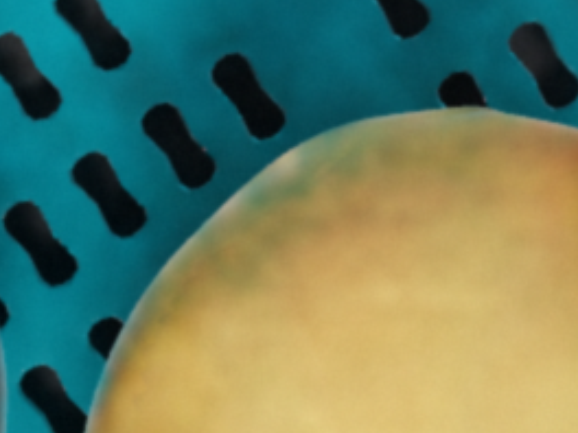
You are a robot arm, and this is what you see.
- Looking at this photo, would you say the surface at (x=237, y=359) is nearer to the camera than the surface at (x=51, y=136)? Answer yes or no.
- Yes
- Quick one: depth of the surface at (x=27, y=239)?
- 19.7 centimetres
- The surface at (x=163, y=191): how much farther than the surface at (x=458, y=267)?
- 4.6 centimetres
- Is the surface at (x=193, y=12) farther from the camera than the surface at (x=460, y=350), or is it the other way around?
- The surface at (x=193, y=12)
